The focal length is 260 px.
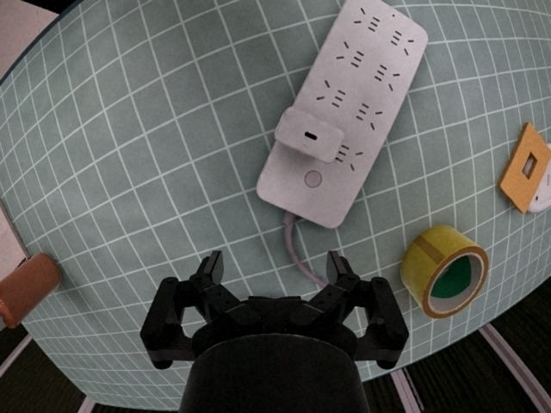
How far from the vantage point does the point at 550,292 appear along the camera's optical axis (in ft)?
1.743

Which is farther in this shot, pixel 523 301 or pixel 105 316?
pixel 523 301

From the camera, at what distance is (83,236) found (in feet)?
0.899

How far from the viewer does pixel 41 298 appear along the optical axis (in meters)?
0.243

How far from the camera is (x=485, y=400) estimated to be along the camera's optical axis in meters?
0.518

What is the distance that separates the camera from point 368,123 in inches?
8.30

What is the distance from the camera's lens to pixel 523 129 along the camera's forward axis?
0.743 feet

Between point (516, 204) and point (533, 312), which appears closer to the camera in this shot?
point (516, 204)

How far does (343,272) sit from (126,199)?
0.241 m

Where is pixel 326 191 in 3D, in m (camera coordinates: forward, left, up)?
(0.230, -0.047, 0.014)

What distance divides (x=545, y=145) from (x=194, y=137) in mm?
473

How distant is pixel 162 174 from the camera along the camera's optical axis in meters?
0.251

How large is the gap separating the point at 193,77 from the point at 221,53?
0.036 m

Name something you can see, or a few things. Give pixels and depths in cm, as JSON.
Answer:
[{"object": "brown bottle", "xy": [40, 281], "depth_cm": 24.4}, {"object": "yellow tape roll", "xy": [469, 262], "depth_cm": 25.1}, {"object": "yellow sponge block", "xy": [508, 183], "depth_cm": 24.2}, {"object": "white plug", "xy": [319, 139], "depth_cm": 17.1}]

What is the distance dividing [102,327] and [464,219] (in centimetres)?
56.5

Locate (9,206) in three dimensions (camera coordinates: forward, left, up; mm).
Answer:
(260, 436, 1)

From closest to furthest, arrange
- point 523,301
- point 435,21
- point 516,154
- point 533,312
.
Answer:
point 435,21 → point 516,154 → point 533,312 → point 523,301

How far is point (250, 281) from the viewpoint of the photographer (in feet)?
0.956
